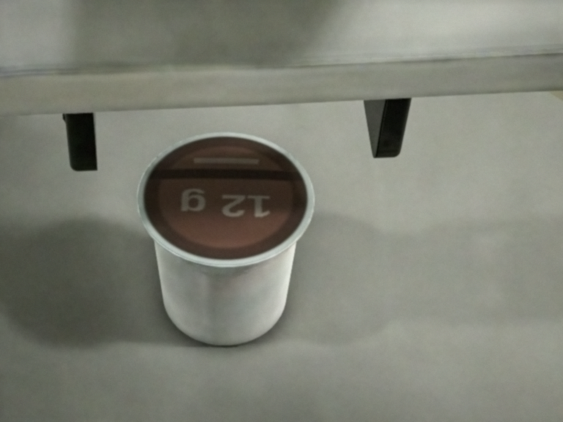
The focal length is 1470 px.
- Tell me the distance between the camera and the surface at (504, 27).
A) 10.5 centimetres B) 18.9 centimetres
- B
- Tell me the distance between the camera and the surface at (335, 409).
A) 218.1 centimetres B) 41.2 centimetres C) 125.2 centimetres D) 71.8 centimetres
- B
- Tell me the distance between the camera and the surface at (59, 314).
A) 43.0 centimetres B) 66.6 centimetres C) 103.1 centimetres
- A
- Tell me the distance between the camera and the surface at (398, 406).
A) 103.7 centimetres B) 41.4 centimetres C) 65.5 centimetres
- B
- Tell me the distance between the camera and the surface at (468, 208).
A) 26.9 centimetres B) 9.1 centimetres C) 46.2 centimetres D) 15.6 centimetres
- C
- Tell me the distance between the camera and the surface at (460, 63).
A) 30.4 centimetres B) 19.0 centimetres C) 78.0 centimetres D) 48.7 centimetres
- B
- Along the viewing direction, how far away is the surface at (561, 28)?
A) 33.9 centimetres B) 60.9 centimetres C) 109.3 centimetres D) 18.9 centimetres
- D
